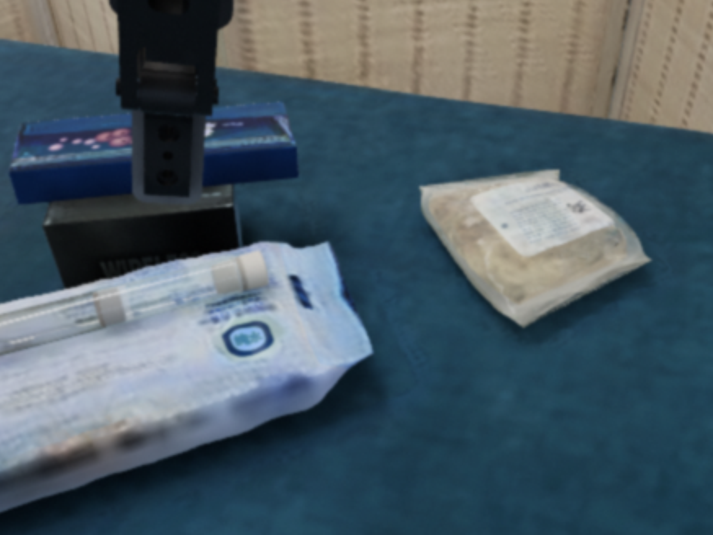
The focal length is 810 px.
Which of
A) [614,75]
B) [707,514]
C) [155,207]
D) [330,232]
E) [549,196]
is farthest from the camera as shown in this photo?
[614,75]

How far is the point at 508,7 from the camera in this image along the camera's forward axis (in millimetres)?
923

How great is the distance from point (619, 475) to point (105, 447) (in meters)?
0.261

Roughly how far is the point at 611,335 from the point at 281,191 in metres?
0.274

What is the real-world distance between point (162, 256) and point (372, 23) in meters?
0.486

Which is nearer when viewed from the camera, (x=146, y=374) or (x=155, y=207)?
(x=146, y=374)

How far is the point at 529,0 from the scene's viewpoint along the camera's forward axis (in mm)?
926

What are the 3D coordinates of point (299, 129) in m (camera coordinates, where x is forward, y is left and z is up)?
(0.703, 0.049, 0.119)

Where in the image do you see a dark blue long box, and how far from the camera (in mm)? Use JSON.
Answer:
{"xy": [59, 145], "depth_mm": 495}

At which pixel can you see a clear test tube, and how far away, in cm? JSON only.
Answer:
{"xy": [155, 299], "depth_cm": 42.9}

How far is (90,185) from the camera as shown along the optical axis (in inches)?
19.16

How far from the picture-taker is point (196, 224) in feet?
1.597

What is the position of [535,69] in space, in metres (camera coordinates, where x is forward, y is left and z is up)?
(0.988, -0.223, 0.246)

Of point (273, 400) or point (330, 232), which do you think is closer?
point (273, 400)

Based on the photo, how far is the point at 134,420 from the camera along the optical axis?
1.318 feet

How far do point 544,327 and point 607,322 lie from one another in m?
0.042

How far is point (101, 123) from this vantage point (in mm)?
515

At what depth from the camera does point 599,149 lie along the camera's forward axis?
66.9 cm

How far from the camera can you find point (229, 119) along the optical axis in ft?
1.692
